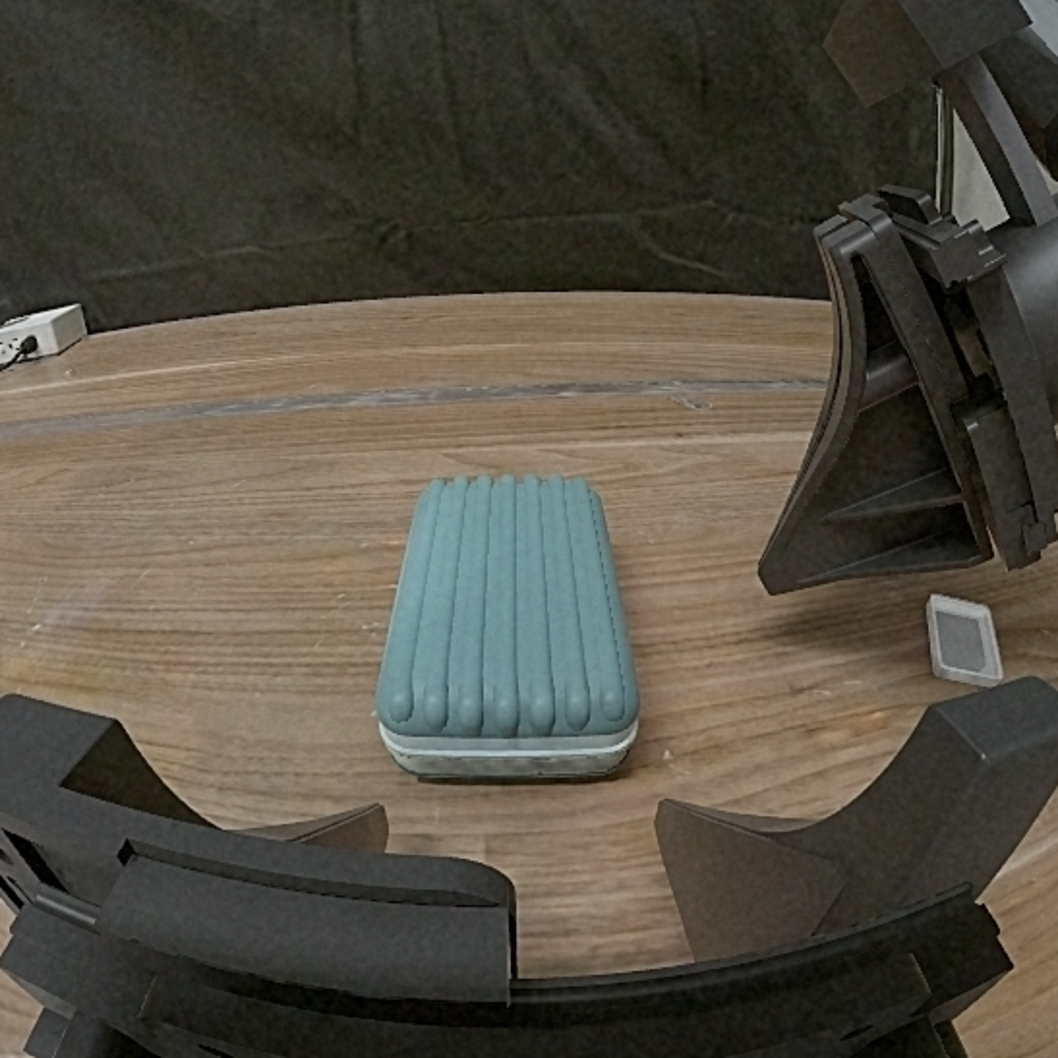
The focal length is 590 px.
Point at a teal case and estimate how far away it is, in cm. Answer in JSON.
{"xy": [519, 650], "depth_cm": 15.9}
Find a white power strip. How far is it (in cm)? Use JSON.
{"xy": [60, 325], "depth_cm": 55.4}
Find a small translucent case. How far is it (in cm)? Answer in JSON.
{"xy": [969, 627], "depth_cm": 19.6}
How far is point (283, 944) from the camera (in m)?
0.03
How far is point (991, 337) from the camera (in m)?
0.10
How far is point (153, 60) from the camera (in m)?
0.47
